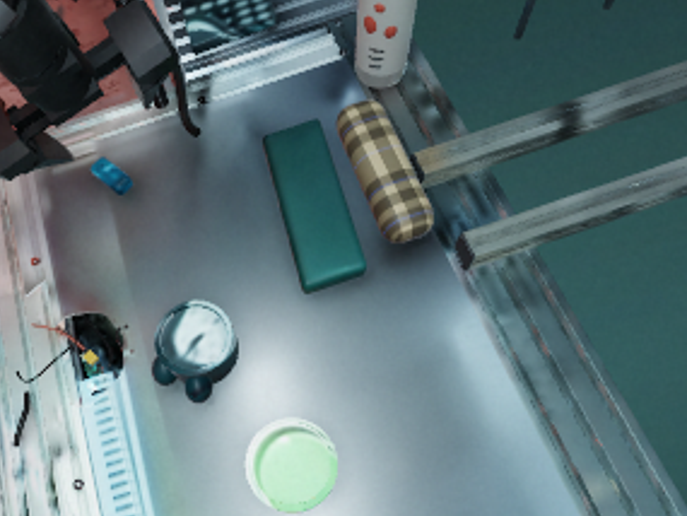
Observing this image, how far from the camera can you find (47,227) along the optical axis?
0.62 meters

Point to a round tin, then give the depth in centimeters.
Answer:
(280, 471), 47.4 centimeters

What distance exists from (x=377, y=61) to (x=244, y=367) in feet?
1.24

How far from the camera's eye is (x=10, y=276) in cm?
59.5

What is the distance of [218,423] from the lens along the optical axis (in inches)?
20.57

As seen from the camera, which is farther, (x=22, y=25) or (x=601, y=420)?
(x=601, y=420)

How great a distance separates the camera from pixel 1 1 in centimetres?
34.7

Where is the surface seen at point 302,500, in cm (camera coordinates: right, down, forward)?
(-3.8, 21.1, 46.3)

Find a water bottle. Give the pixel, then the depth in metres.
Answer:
(384, 44), 0.665 metres

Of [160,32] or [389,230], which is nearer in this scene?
[160,32]

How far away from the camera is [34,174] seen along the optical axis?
65.7 centimetres

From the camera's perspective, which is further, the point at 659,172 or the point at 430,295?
the point at 659,172

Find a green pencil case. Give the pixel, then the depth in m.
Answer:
(302, 208), 0.613 m

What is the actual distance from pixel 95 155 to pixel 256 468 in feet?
1.42

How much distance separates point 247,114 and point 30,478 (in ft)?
1.56

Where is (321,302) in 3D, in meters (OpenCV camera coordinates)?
(-0.028, 0.049, 0.588)

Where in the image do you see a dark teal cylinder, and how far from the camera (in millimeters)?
(201,360), 507 millimeters

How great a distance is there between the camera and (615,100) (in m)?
0.69

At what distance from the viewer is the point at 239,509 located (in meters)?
0.48

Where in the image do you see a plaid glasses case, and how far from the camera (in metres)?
[360,121], 0.645 metres

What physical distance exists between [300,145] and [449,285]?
8.87 inches

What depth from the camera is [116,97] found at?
70.6cm
